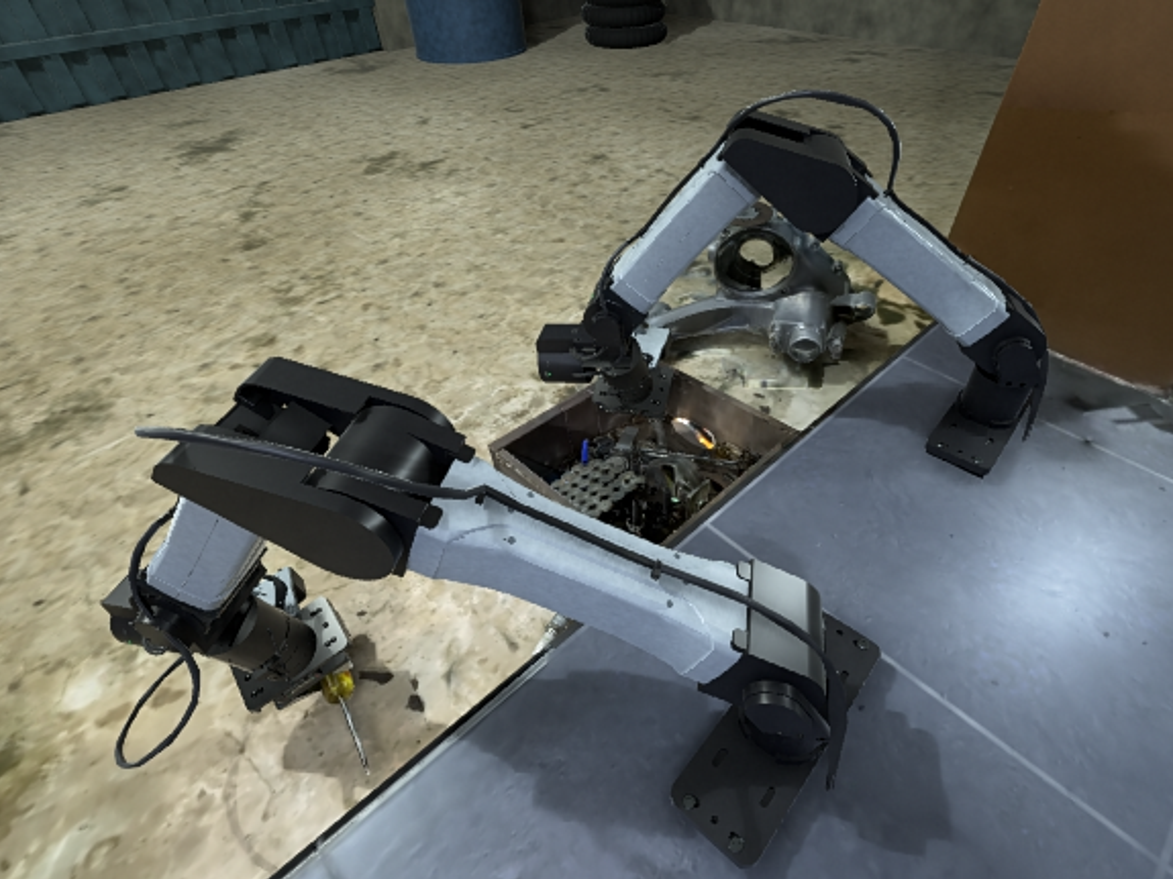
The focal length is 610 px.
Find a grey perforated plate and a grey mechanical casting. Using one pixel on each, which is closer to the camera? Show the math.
Grey perforated plate: at (588, 472), depth: about 83.9 cm
Grey mechanical casting: at (792, 321), depth: about 102.3 cm
Comparison: 83.9 < 102.3
Answer: grey perforated plate
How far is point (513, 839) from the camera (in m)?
0.420
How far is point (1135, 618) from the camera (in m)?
0.542
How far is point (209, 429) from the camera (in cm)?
31.3
